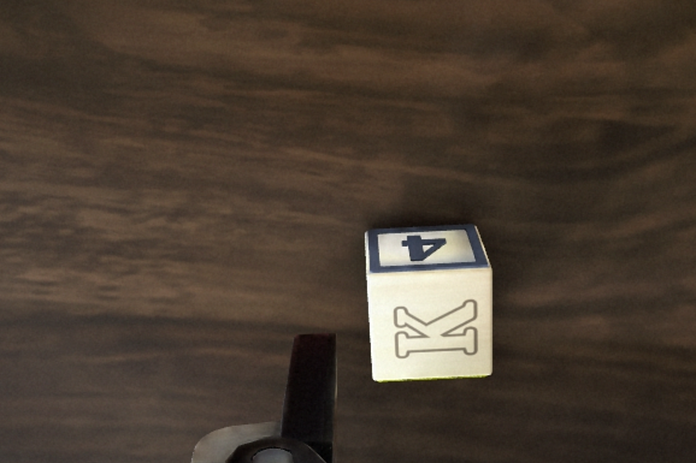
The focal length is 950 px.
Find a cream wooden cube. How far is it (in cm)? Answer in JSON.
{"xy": [418, 298], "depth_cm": 22.2}
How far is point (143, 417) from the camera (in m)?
0.269
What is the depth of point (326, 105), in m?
0.234
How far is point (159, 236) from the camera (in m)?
0.247
